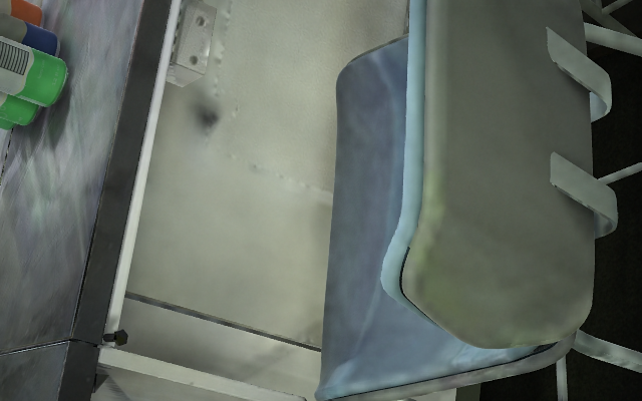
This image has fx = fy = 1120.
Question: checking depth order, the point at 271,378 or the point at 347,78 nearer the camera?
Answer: The point at 347,78

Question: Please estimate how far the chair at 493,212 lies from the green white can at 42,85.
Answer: Around 0.70 m

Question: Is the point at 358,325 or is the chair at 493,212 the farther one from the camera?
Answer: The point at 358,325

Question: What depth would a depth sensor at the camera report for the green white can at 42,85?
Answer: Around 1.42 m

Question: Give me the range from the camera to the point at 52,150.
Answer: Around 1.41 m

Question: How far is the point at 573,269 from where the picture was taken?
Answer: Around 1.09 m

